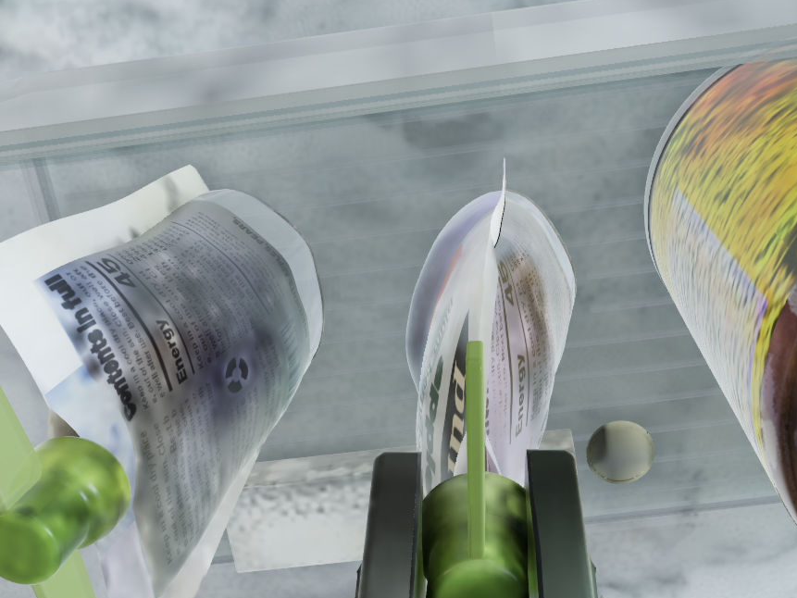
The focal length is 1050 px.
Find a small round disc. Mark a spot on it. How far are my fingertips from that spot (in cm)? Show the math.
Where the fingertips would meet: at (477, 503), depth ≈ 15.4 cm
Small round disc: at (616, 447), depth ≈ 29.1 cm
Ahead = object depth - fingertip depth = 29.1 - 15.4 = 13.7 cm
Right of the fingertips ≈ 3.9 cm
Down from the fingertips ≈ 0.8 cm
Total distance = √(ahead² + right² + down²) = √(13.7² + 3.9² + 0.8²) = 14.3 cm
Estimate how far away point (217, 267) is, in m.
0.227
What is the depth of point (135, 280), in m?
0.198
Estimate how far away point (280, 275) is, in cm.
25.1
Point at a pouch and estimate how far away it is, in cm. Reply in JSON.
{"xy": [161, 363], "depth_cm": 19.6}
